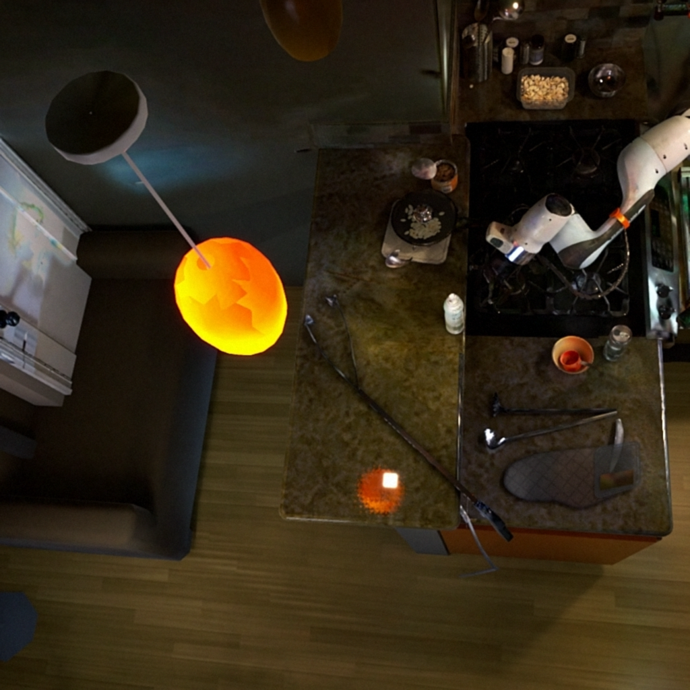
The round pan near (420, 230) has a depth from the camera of 7 ft.
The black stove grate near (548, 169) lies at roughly 8 ft from the camera.
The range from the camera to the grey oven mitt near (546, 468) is 7 ft.
